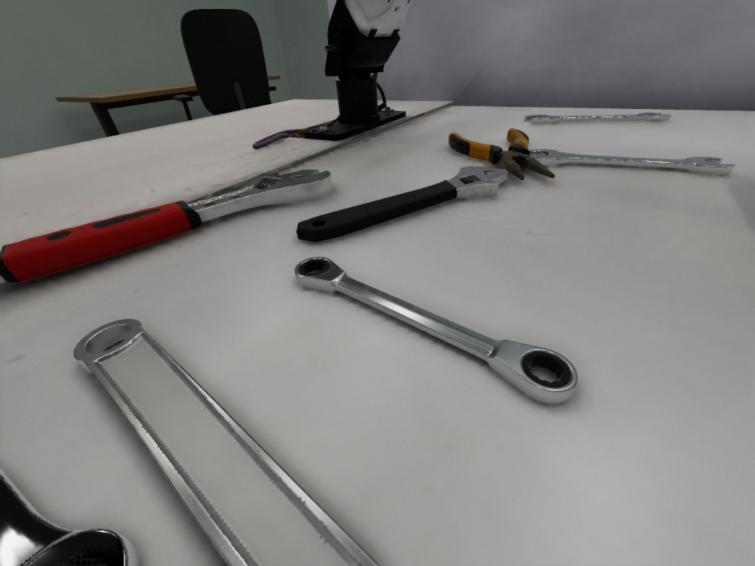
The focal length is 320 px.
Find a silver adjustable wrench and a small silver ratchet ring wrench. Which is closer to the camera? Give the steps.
Silver adjustable wrench: pixel (248, 488), depth ~ 8.6 cm
Small silver ratchet ring wrench: pixel (513, 353), depth ~ 12.1 cm
Comparison: 8.6 < 12.1
Closer: silver adjustable wrench
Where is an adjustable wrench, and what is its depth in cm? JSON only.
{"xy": [268, 188], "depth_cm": 27.0}
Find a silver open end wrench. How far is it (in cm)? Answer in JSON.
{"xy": [691, 162], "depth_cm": 27.8}
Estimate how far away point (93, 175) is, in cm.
37.7
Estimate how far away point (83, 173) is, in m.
0.388
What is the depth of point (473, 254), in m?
0.193
